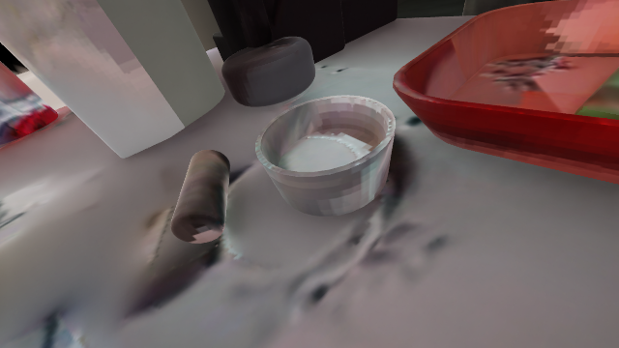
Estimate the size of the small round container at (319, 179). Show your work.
True size ≈ 4.4 cm
Opposite edges: (256, 155), (390, 155)
Size in the image = 390 − 256 = 134 px
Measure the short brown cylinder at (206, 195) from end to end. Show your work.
True size ≈ 3.9 cm
Opposite edges: (192, 242), (220, 152)
Size in the image = √((220 − 192)² + (242 − 152)²) = 94 px
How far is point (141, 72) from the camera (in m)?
0.135
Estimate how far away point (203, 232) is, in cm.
7.5
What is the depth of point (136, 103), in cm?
13.7
